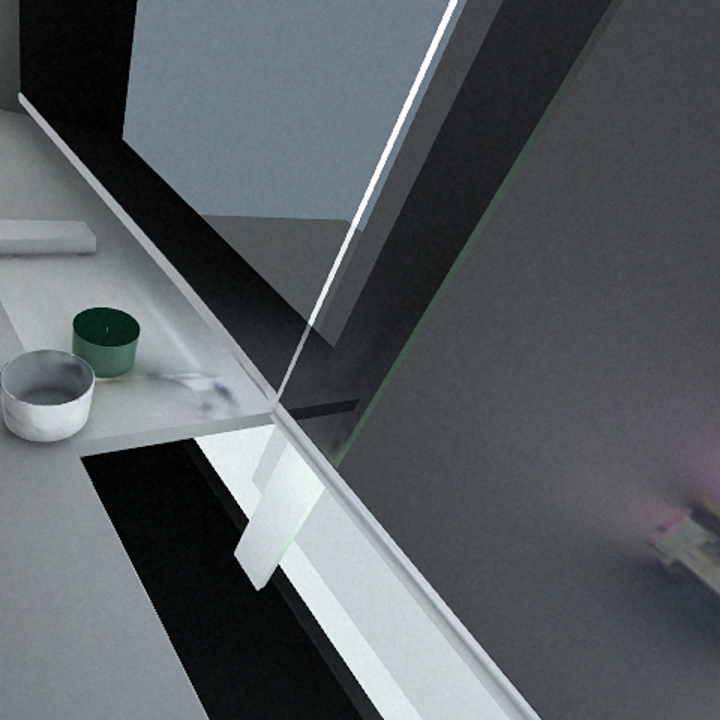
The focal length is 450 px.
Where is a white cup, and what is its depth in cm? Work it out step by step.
Location: (48, 390)
Endpoints: (46, 349), (46, 440)
Apparent size = 440 - 349 = 91 px
Real size ≈ 10.3 cm
Depth = focal length · real size / apparent size = 450 · 10.3 / 91 = 50.9 cm
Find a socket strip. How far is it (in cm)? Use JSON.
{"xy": [11, 242], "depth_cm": 70.1}
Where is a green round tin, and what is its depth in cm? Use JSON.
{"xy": [122, 360], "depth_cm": 58.6}
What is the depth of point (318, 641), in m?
1.07
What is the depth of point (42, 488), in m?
0.45
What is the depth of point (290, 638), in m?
1.06
